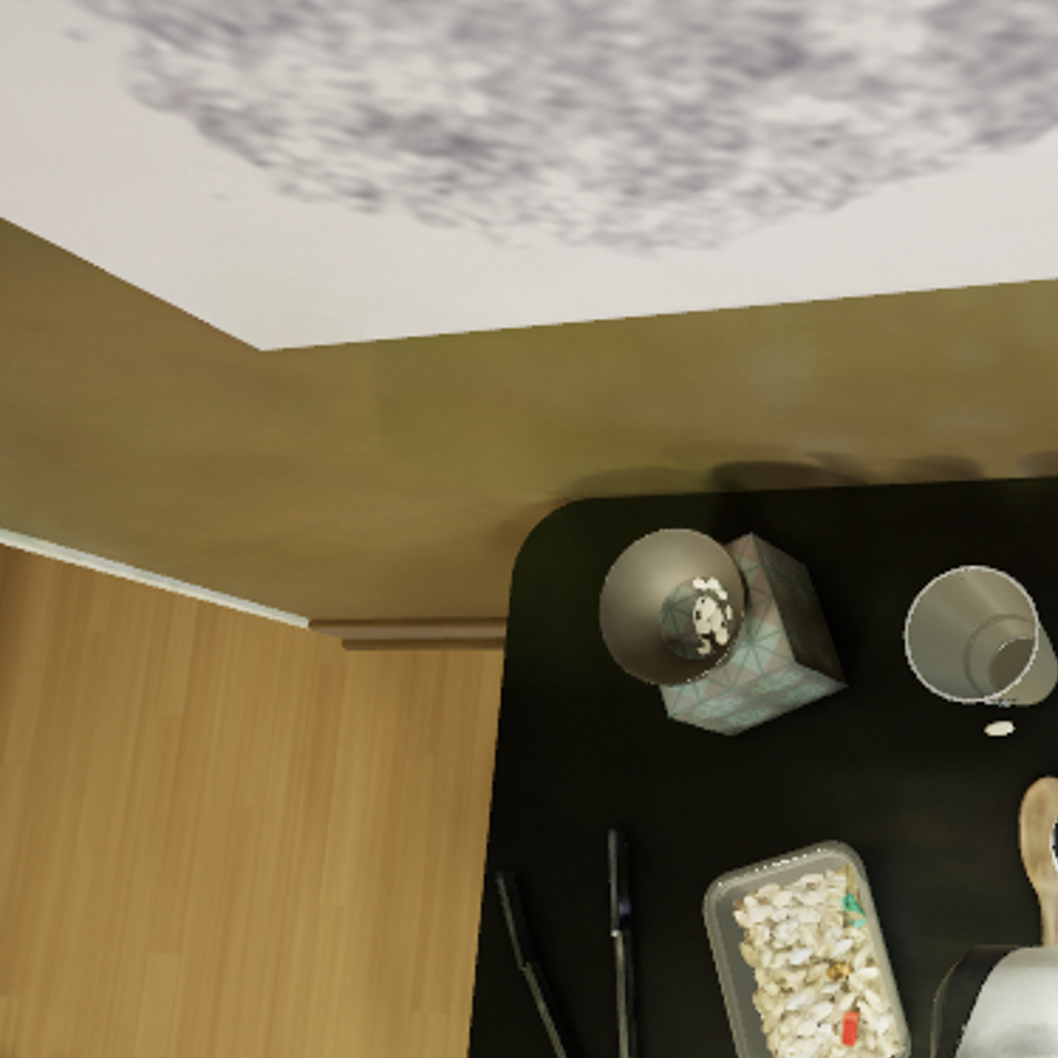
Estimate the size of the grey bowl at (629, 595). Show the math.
Real size ≈ 12.3 cm
Edge pixels: (676, 529), (676, 686)
Size in the image = 686 − 529 = 157 px
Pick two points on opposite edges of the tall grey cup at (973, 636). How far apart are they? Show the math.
Real size ≈ 10.4 cm
Edge pixels: (905, 636), (1048, 636)
Size in the image = 1048 − 905 = 143 px
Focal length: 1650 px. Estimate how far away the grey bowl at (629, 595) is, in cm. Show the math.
Distance from the camera = focal length × real size ÷ size in the image = 1650 × 12.3 ÷ 157 = 129.3 cm
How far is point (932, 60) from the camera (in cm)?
64.3
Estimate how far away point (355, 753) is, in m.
2.37
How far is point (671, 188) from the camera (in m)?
0.77
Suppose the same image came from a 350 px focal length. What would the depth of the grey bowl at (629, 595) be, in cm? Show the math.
Distance from the camera = focal length × real size ÷ size in the image = 350 × 12.3 ÷ 157 = 27.4 cm
